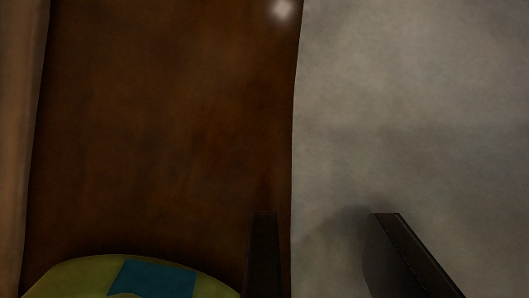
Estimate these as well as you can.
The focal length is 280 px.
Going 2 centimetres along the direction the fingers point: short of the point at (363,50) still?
No.

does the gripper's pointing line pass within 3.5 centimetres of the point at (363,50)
No.

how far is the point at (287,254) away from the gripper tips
The point at (287,254) is 2.2 centimetres away.

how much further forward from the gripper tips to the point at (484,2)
The point at (484,2) is 1.0 centimetres ahead.

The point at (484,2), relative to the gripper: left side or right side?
I'm going with right.

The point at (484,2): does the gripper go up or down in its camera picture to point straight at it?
Up, as the camera sees it.

